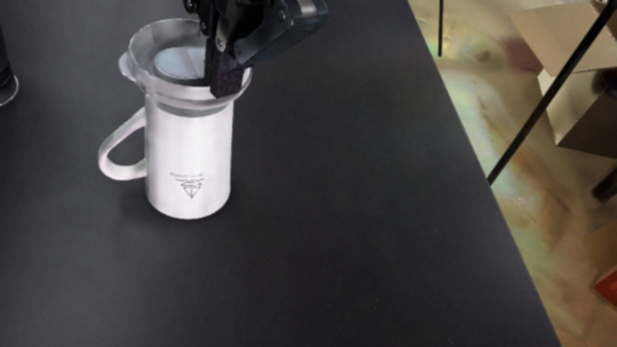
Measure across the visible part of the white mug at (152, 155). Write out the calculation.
Physical size ~ 11.4 cm
Edges: (98, 152), (230, 161)
Apparent size = sqrt((230 - 98)**2 + (161 - 152)**2) = 132 px
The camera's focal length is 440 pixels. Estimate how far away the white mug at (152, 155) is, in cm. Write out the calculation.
Distance = focal length * physical size / apparent size = 440 * 11.4 / 132 = 38.0 cm
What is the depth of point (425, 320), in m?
0.412
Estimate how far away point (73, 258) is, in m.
0.382
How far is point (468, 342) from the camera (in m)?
0.406
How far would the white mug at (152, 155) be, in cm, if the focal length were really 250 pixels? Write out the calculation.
Distance = focal length * physical size / apparent size = 250 * 11.4 / 132 = 21.6 cm
